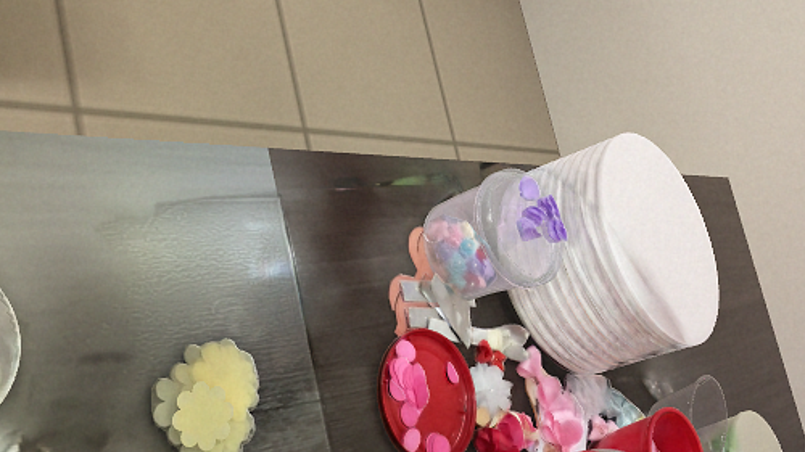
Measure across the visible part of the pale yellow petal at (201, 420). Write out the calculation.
Physical size ≈ 3.3 cm
Edges: (197, 442), (208, 386)
Size in the image = sqrt((208 - 197)^2 + (442 - 386)^2) = 57 px
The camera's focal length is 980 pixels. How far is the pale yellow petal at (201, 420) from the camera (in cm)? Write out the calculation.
Distance = focal length * physical size / size in the image = 980 * 3.3 / 57 = 56.7 cm
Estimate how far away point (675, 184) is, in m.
0.959
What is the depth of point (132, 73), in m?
1.548
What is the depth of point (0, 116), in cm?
134.6
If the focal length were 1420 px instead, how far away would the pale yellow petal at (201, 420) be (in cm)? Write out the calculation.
Distance = focal length * physical size / size in the image = 1420 * 3.3 / 57 = 82.2 cm
